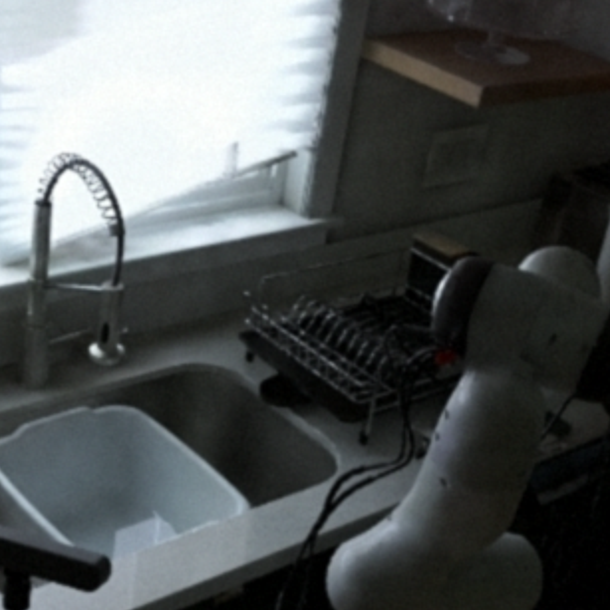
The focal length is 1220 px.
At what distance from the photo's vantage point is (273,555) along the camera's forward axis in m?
1.74

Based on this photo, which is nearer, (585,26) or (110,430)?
(110,430)

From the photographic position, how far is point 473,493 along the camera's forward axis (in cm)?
125.9

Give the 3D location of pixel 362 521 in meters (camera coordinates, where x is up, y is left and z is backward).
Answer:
(-0.331, -0.088, -1.855)

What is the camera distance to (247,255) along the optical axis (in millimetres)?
2356

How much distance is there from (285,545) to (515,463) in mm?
602

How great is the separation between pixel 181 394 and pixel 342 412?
0.34m

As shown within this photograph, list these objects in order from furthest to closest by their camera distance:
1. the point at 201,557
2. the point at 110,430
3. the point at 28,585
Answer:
1. the point at 110,430
2. the point at 201,557
3. the point at 28,585

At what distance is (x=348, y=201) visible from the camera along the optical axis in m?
2.48

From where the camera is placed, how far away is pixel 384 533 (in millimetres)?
1352

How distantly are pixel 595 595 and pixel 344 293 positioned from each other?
0.85 m

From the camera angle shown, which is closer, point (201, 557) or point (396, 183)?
point (201, 557)

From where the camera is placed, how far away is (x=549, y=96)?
224.6 centimetres

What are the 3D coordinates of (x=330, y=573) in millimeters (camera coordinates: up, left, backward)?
(-304, -29, -1373)

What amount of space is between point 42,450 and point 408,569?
874 mm

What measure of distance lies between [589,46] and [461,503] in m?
1.43

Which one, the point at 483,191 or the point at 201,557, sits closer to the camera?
the point at 201,557

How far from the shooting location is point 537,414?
122.9 centimetres

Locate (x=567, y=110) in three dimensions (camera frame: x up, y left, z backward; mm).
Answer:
(444, -599, -2839)

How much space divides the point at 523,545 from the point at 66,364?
0.98 m

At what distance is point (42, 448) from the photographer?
2001mm

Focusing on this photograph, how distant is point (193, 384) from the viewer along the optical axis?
2.21m

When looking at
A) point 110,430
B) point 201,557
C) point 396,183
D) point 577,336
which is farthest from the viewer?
point 396,183
